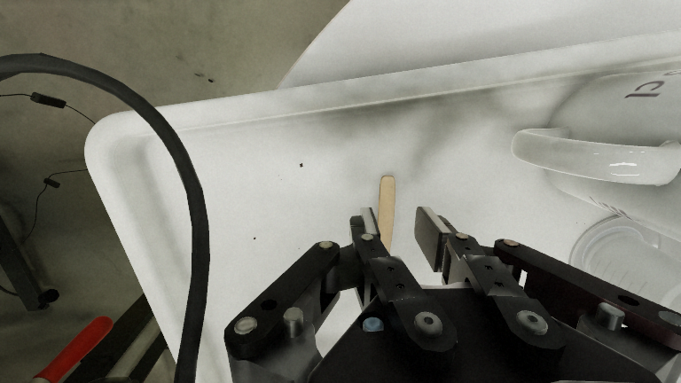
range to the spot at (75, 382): 357 mm
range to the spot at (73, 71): 83 mm
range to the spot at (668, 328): 77 mm
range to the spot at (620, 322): 83 mm
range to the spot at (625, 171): 113 mm
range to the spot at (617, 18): 172 mm
